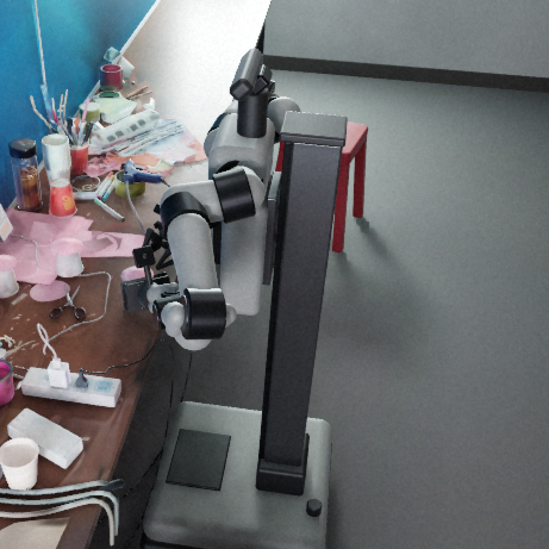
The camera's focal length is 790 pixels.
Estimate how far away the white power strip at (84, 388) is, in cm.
158.8
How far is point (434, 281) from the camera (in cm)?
323.3
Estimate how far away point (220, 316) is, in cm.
131.7
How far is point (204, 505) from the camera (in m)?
2.081
